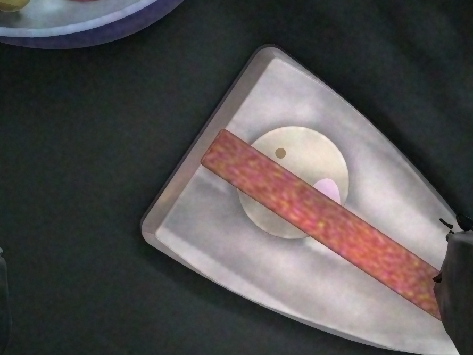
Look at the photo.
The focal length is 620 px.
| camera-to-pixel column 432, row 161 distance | 22.1 cm |
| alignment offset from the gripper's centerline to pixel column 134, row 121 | Left by 4.1 cm; down by 2.3 cm |
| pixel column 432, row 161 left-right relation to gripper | Right |
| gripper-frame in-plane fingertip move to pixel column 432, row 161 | Right by 6.3 cm; down by 3.8 cm |
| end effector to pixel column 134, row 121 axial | 12.9 cm |
